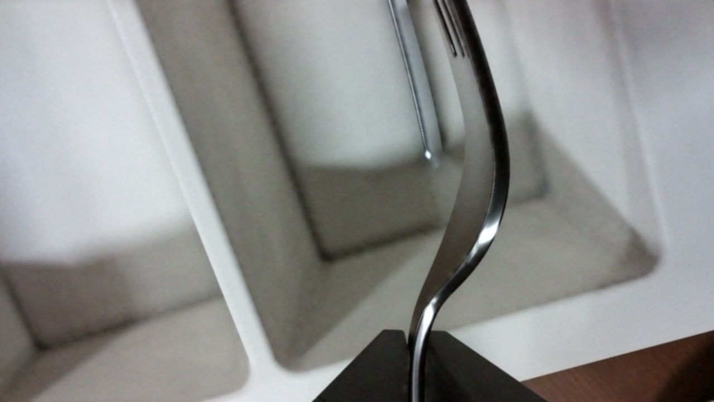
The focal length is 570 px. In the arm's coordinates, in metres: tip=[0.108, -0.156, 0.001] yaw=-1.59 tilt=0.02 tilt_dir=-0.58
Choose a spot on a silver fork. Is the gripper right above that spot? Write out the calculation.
Silver fork: at (420, 89)
Going straight down, the gripper lands at: (392, 240)
Gap right in the image ≈ 0.005 m
Gap up in the image ≈ 0.047 m
Image right, in the arm's axes = (cos(yaw), sin(yaw)) = (cos(-1.59), sin(-1.59)) = (-0.019, -1.000)
Image up, in the arm's axes = (-sin(yaw), cos(yaw)) = (1.000, -0.019)
Move = gap right × image right + gap up × image up = 0.005 × (-0.019, -1.000) + 0.047 × (1.000, -0.019) = (0.047, -0.006) m
Goal = tip + move = (0.108, -0.156) + (0.047, -0.006) = (0.155, -0.162) m
Distance to move = √(0.047² + (-0.006)²) = 0.047 m
Lined up (within 0.02 m)? 0.047 ≥ 0.02, so no
